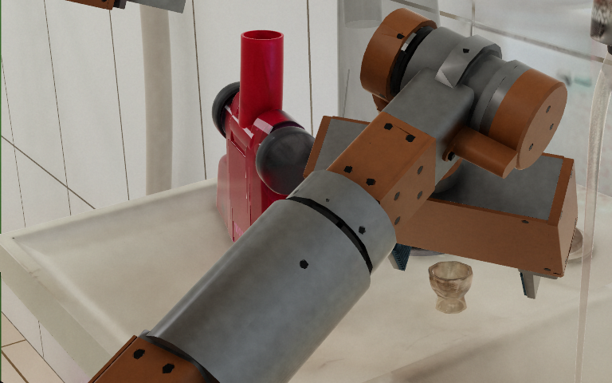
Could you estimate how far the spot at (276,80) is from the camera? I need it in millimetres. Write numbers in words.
Nine hundred fifty-three millimetres.
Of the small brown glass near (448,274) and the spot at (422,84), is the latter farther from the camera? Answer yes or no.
No.
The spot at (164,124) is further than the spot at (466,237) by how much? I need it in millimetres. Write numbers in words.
One thousand fifty-three millimetres.
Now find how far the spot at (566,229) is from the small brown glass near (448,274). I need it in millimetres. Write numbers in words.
Two hundred twenty-five millimetres.
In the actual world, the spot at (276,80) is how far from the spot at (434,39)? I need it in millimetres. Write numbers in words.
Four hundred two millimetres.
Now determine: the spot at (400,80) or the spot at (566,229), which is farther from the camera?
The spot at (566,229).
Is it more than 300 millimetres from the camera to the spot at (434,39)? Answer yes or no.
Yes.
